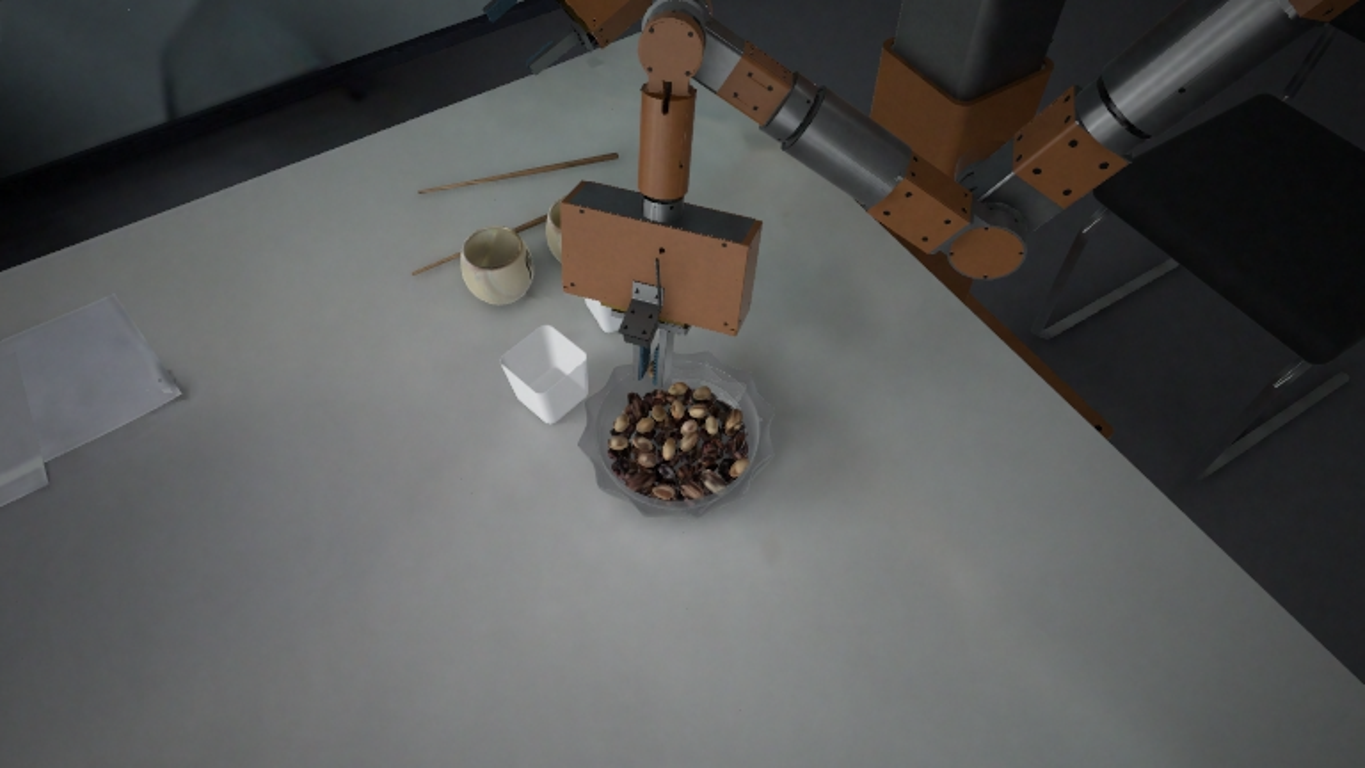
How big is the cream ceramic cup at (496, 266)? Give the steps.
Actual size ≈ 8.7 cm
Opposite edges: (496, 226), (496, 304)
Size in the image = 304 - 226 = 78 px
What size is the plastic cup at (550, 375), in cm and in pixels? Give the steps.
Actual size ≈ 8.2 cm
Opposite edges: (522, 341), (575, 405)
Size in the image = sqrt((575 - 522)^2 + (405 - 341)^2) = 83 px
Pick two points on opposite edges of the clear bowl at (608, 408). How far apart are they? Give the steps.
Actual size ≈ 17.2 cm
Opposite edges: (581, 435), (769, 435)
Size in the image = 769 - 581 = 188 px
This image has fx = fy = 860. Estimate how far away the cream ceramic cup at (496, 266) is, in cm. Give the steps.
Depth = focal length * actual size / size in the image = 860 * 8.7 / 78 = 95.9 cm
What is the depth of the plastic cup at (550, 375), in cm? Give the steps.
Depth = focal length * actual size / size in the image = 860 * 8.2 / 83 = 85.0 cm
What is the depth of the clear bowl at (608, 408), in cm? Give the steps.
Depth = focal length * actual size / size in the image = 860 * 17.2 / 188 = 78.7 cm
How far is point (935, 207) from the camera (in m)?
0.673
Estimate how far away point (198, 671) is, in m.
0.726
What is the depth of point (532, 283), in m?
0.969
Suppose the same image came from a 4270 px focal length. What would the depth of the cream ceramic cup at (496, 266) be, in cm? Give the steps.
Depth = focal length * actual size / size in the image = 4270 * 8.7 / 78 = 476.3 cm
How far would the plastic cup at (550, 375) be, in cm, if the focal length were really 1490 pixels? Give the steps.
Depth = focal length * actual size / size in the image = 1490 * 8.2 / 83 = 147.2 cm
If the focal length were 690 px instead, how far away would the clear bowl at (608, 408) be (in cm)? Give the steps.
Depth = focal length * actual size / size in the image = 690 * 17.2 / 188 = 63.1 cm
